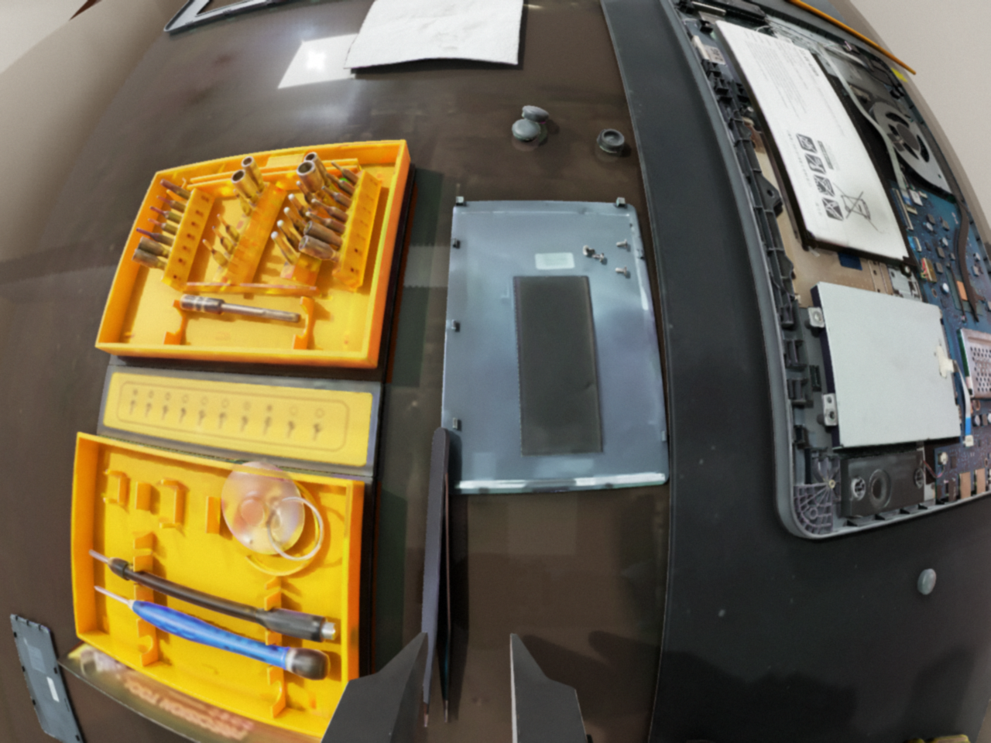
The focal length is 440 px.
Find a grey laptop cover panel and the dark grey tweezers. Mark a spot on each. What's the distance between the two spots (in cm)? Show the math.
Grey laptop cover panel: at (589, 419), depth ≈ 15.8 cm
Dark grey tweezers: at (439, 492), depth ≈ 14.6 cm
Difference across the image ≈ 5.8 cm
Depth difference = 15.8 - 14.6 = 1.2 cm
Total distance = √(difference across the image² + depth difference²) = √(5.8² + 1.2²) = 5.9 cm
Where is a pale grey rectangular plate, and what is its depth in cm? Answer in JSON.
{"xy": [873, 373], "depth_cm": 14.3}
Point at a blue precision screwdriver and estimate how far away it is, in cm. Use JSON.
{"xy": [279, 656], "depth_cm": 12.2}
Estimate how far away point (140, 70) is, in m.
0.234
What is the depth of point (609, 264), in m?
0.175
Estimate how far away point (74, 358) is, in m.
0.167
